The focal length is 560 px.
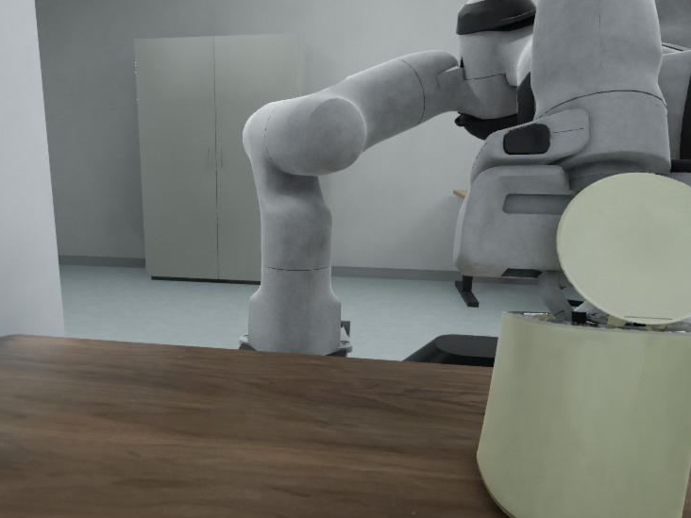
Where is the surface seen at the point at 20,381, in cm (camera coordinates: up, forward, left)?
(-14.7, 60.3, 38.8)

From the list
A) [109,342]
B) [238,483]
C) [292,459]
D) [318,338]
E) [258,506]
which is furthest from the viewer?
[318,338]

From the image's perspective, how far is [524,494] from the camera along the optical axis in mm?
409

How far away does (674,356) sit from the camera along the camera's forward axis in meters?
0.369

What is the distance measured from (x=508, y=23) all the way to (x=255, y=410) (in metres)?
0.632

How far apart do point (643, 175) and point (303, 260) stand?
1.649 ft

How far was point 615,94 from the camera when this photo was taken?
0.426m

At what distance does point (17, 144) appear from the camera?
2.619 feet

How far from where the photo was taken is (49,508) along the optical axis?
387mm

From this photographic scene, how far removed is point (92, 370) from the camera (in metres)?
0.650

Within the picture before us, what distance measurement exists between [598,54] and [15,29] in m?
0.785

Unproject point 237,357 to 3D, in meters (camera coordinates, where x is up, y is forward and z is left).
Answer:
(-0.133, 0.724, 0.148)

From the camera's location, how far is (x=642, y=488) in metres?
0.386

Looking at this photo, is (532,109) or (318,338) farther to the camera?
(318,338)

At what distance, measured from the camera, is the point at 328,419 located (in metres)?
0.567

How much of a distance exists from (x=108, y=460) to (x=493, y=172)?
39.7cm

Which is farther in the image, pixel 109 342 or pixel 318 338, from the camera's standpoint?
pixel 318 338
